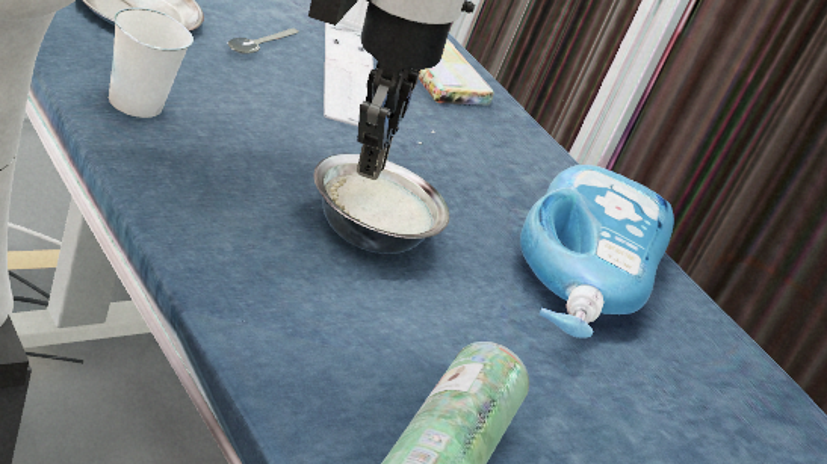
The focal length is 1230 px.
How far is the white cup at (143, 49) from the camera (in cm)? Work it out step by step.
True size ≈ 10.4 cm
Opposite edges: (117, 108), (161, 12)
Size in pixels = √((161 − 117)² + (108 − 12)²) = 106 px
Depth = focal length × true size / size in pixels = 1230 × 10.4 / 106 = 120.7 cm
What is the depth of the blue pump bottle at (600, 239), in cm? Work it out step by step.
True size ≈ 14.4 cm
Opposite edges: (527, 213), (660, 261)
Size in pixels = √((660 − 527)² + (261 − 213)²) = 141 px
Depth = focal length × true size / size in pixels = 1230 × 14.4 / 141 = 125.6 cm
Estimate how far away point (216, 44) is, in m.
1.379
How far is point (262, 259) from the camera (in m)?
1.090
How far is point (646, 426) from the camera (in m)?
1.099
